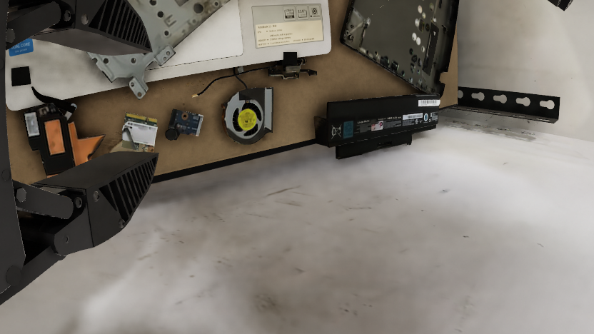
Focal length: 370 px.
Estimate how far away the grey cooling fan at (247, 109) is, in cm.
31.8
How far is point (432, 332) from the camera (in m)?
0.133
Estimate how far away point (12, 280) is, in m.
0.063
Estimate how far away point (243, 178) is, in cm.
34.7
